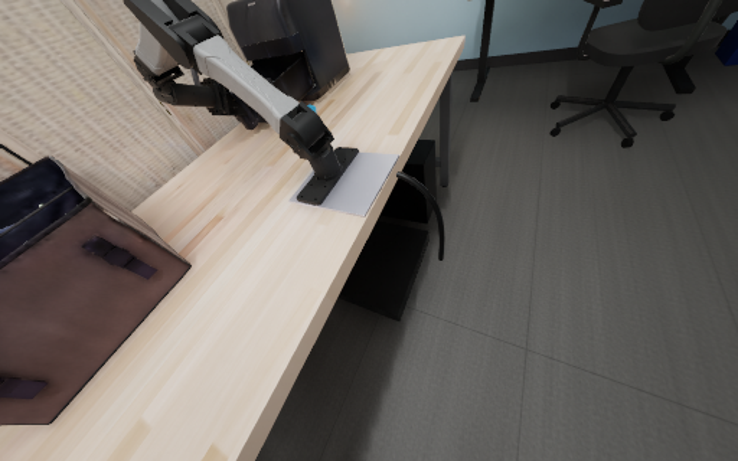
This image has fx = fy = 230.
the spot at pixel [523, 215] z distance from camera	127.8cm
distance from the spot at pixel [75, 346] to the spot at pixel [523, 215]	161.6cm
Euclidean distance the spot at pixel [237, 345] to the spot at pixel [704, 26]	200.6cm
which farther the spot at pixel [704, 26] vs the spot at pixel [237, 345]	the spot at pixel [704, 26]
